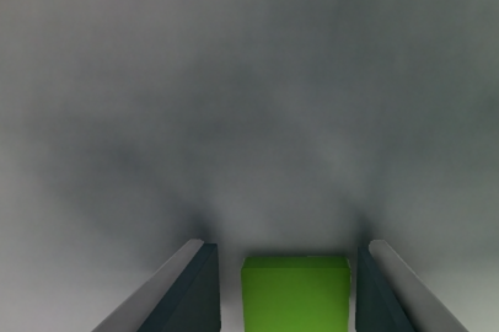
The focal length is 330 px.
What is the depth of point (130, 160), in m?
0.073
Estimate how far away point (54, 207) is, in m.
0.077
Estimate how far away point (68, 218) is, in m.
0.078
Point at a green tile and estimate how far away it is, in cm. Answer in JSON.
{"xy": [274, 314], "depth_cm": 7.9}
